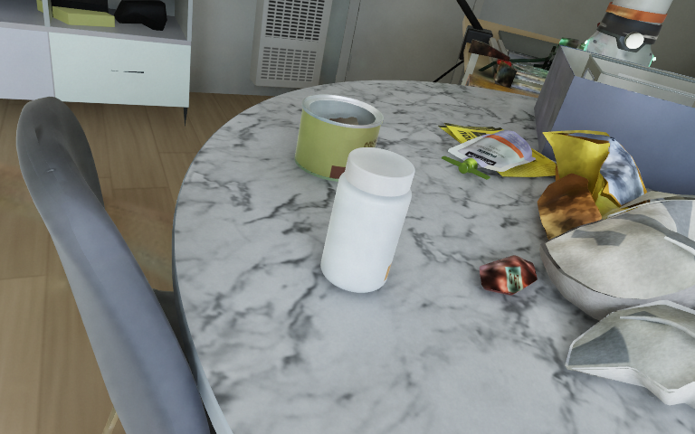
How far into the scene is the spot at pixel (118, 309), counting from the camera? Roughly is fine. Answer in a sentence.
That's 27 cm.
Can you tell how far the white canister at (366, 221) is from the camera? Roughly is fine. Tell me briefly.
Close to 33 cm.
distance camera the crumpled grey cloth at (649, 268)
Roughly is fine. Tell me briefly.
38 cm, roughly.
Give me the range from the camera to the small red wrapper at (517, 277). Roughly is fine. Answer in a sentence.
I'd say 40 cm.
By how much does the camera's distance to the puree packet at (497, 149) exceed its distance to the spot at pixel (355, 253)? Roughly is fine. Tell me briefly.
Something like 28 cm.
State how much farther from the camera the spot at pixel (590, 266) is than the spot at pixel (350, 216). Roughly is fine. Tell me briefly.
6 cm, approximately.
